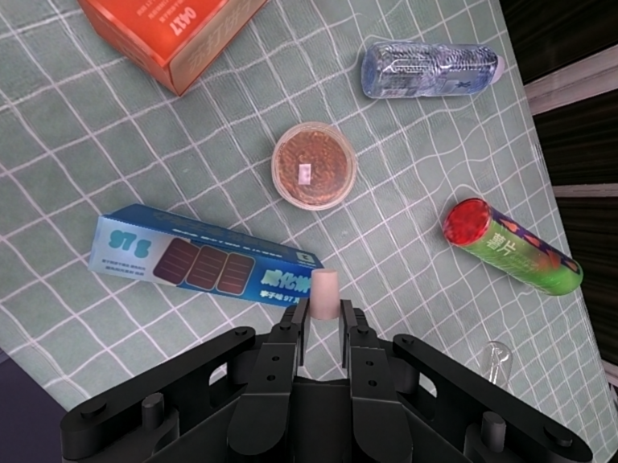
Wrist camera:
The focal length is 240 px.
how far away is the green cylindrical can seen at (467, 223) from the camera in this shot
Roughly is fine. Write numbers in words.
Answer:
Thirty centimetres.
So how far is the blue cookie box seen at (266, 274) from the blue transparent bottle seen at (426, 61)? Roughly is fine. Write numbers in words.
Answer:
Twenty-eight centimetres.
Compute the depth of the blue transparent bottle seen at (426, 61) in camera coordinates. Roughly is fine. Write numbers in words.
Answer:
Twenty-four centimetres.
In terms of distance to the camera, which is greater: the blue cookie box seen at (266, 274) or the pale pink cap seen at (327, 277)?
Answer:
The blue cookie box.
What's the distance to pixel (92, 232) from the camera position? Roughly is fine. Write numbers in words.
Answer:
Twenty-six centimetres.
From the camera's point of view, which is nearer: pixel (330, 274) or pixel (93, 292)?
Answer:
Pixel (330, 274).
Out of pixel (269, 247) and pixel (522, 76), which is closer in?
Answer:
Pixel (269, 247).
